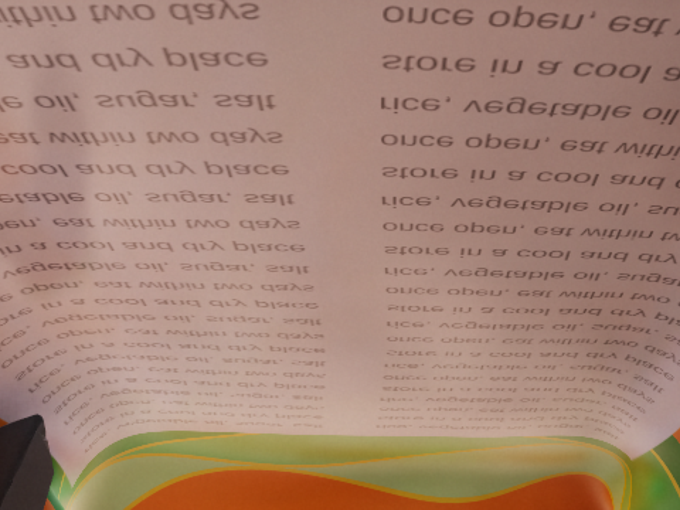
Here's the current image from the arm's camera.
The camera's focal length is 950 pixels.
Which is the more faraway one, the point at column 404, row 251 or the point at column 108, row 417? Farther: the point at column 108, row 417
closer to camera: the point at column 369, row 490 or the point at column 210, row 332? The point at column 210, row 332 sits closer.
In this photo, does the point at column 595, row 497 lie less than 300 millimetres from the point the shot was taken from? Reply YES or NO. YES
